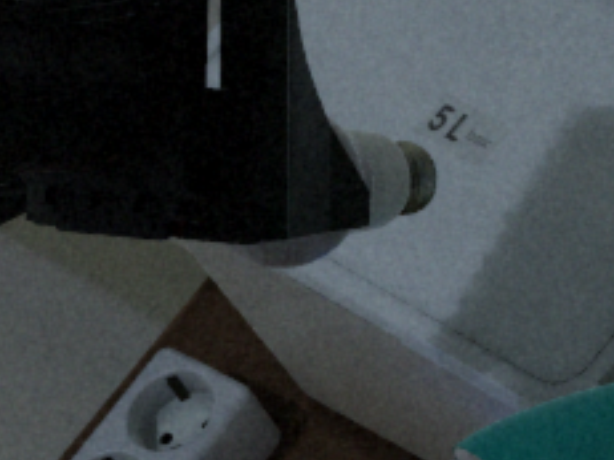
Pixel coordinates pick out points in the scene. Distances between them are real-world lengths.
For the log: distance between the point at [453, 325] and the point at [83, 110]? About 0.28 m.
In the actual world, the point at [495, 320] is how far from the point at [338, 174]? About 0.16 m, straight-line.
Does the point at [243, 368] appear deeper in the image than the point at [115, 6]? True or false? True
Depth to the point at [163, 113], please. 1.69 m, roughly.
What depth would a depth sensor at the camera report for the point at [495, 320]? Close to 1.88 m.
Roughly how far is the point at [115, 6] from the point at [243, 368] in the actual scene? Looks like 0.50 m.
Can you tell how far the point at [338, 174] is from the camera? Its depth is about 1.74 m.
